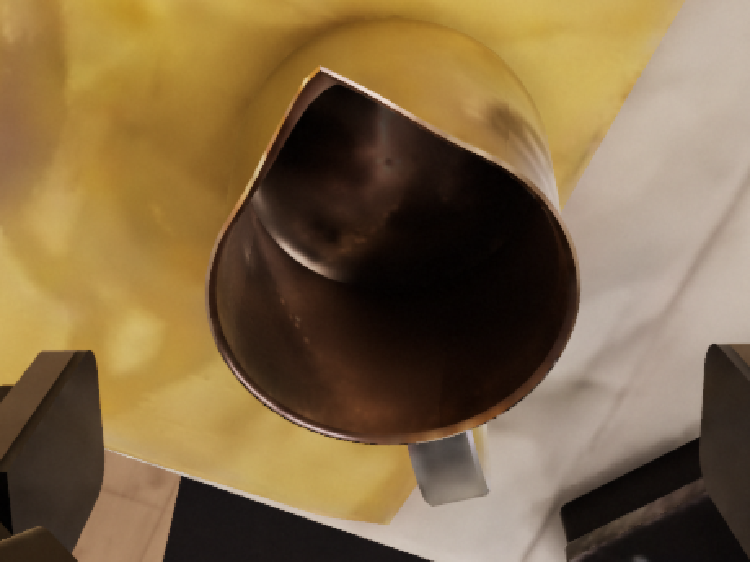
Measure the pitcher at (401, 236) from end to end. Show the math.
Actual size ≈ 9.1 cm
Opposite edges: (302, 426), (497, 55)
Size in the image = √((497 − 302)² + (426 − 55)²) = 419 px
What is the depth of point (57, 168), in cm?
26.5
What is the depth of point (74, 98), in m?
0.256
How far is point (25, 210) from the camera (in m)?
0.270
